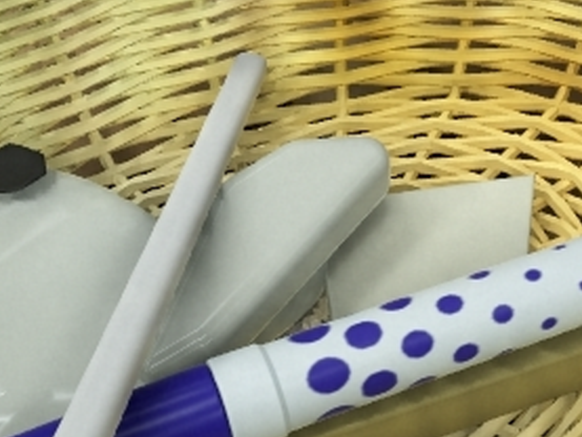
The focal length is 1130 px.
Tell me: point (477, 408) or point (532, 45), which is nearer the camera?
Answer:
point (477, 408)
Who is nearer to the camera, the polka dot marker near (448, 314) or point (414, 55)?
Answer:
polka dot marker near (448, 314)
Where along the depth axis is point (261, 154), counting from the camera (millimeters)? Digits only.
Answer:
236
How far is the polka dot marker near (448, 314) to point (261, 154) (millimeters)? Digits only.
Answer:
71
Say whether point (459, 307) is located less than 240 mm from the camera that shot this. Write 1 for yes and 0 for no.
Answer:
1
Who is nearer to the camera, point (257, 383) or point (251, 179)?
Answer:
point (257, 383)
Report the point-to-point distance between point (477, 408) and point (414, 55). In millimeters, please. Digits only.
Answer:
85
